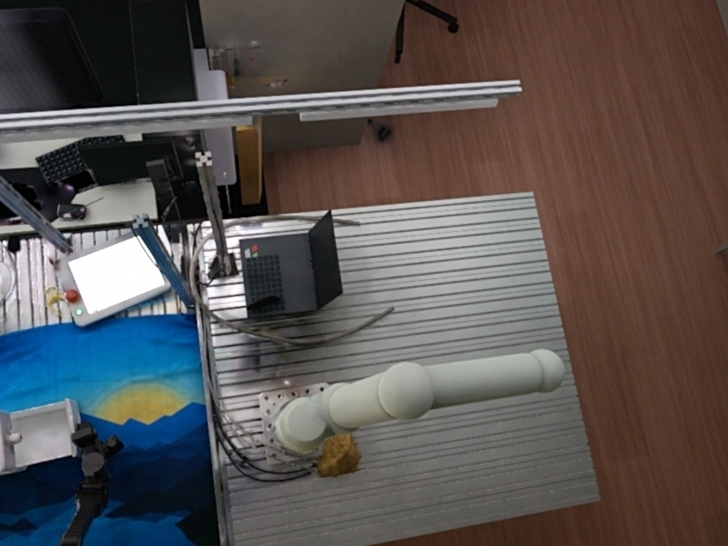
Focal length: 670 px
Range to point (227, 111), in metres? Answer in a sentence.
From the viewpoint of this photo, point (227, 111) is 1.47 m away.
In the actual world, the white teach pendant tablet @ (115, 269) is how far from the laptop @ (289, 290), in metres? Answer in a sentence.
The actual distance between the white teach pendant tablet @ (115, 269) and the laptop @ (289, 290) is close to 0.55 m.
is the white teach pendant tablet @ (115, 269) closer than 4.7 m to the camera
yes
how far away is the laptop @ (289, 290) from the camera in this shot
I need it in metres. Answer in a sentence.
The distance between the lens and the laptop @ (289, 290) is 2.17 m.
